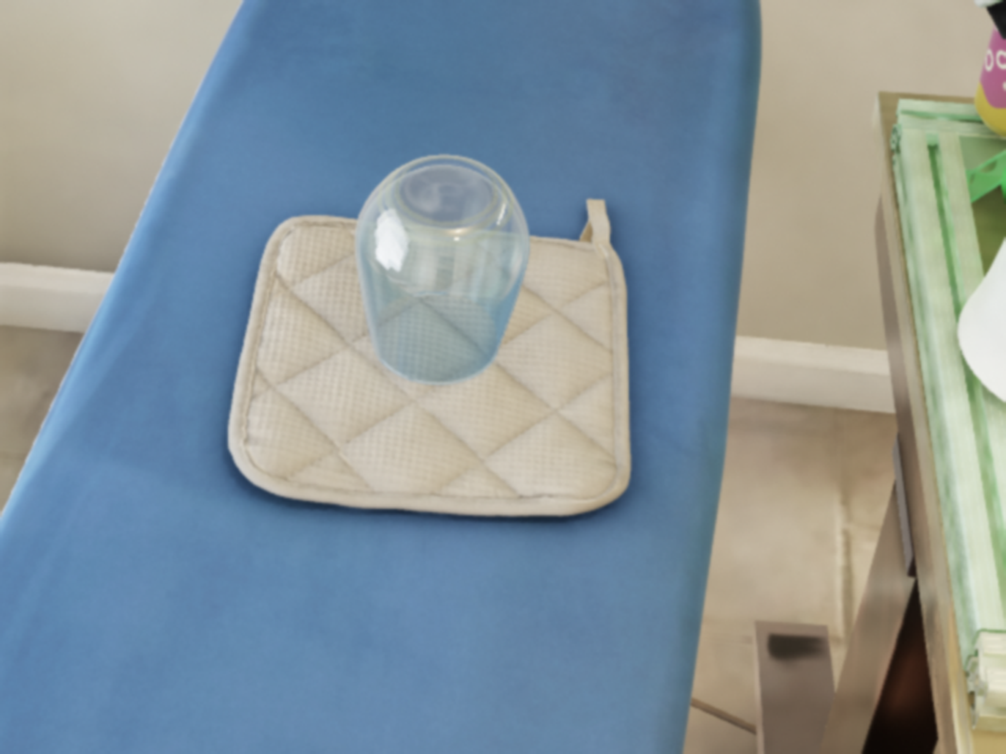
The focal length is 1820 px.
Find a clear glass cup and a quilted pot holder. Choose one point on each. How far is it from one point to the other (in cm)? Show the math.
Clear glass cup: pixel (429, 211), depth ≈ 90.4 cm
Quilted pot holder: pixel (352, 450), depth ≈ 93.1 cm
Offset across the image ≈ 12.6 cm
Depth offset = 93.1 − 90.4 = 2.7 cm
Straight-line distance = √(offset across the image² + depth offset²) = √(12.6² + 2.7²) = 12.9 cm
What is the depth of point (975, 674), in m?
0.951
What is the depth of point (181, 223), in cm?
105.6
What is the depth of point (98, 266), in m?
2.216
